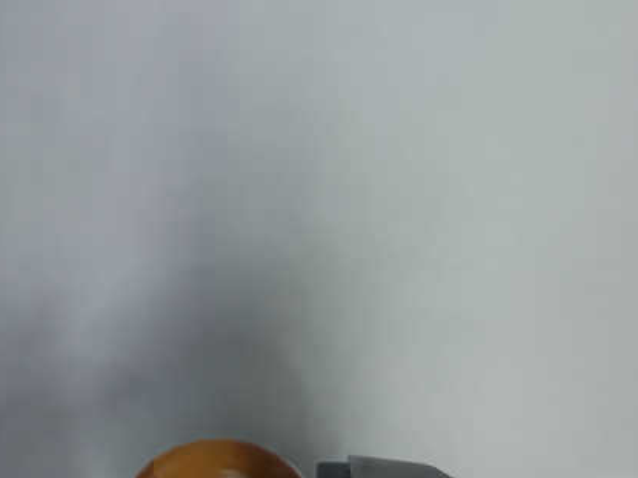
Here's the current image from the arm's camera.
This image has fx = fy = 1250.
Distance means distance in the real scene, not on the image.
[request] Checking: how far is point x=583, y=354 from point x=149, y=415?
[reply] around 5.4cm
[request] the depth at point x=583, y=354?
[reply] around 15.4cm
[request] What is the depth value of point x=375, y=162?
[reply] around 14.4cm
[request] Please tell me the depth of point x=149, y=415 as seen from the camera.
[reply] around 15.3cm
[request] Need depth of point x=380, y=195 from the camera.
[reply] around 14.5cm
